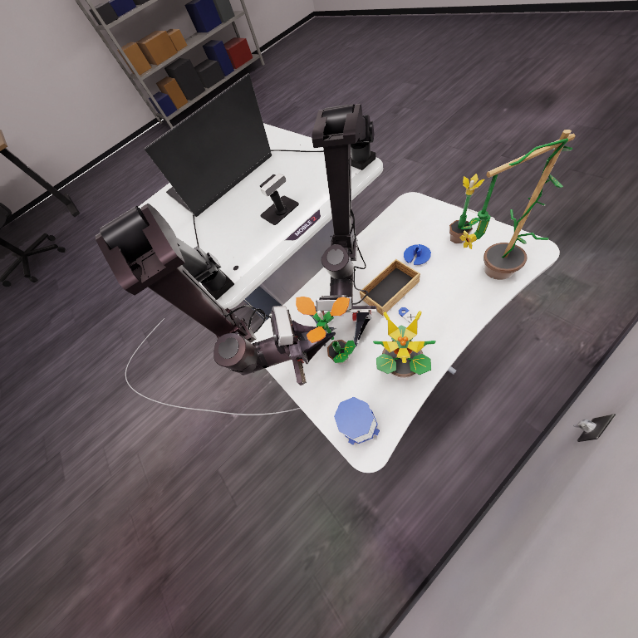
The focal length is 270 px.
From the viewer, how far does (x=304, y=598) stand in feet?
3.16

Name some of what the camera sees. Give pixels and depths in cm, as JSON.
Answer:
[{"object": "cage lid", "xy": [425, 256], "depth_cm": 72.8}, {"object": "small potted plant", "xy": [337, 347], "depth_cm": 59.6}, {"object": "climbing potted plant", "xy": [503, 262], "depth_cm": 61.7}, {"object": "laptop", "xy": [230, 150], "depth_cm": 89.5}, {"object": "pumpkin plant", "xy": [402, 365], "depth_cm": 56.3}, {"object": "wooden crate", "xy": [388, 292], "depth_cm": 70.8}]

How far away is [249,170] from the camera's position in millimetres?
1003

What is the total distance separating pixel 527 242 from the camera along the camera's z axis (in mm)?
681

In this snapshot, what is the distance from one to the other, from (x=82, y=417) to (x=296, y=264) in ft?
5.46

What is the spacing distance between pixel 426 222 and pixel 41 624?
2211 mm

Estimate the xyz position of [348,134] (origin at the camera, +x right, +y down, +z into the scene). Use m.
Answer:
(0.054, -0.339, 0.492)

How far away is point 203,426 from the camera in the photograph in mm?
1382

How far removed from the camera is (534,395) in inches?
42.53

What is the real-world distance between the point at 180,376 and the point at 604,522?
5.612 ft

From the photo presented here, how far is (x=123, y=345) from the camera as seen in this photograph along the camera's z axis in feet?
5.95

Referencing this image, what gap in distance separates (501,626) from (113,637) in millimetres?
1452

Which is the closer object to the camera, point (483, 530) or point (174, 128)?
point (174, 128)

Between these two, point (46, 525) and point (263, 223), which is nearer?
point (263, 223)

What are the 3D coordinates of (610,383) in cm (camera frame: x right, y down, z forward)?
(92.7, 20.5, 85.3)

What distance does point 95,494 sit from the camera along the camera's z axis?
1355mm

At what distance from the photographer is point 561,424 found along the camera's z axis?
3.055 feet

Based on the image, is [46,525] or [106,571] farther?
[46,525]
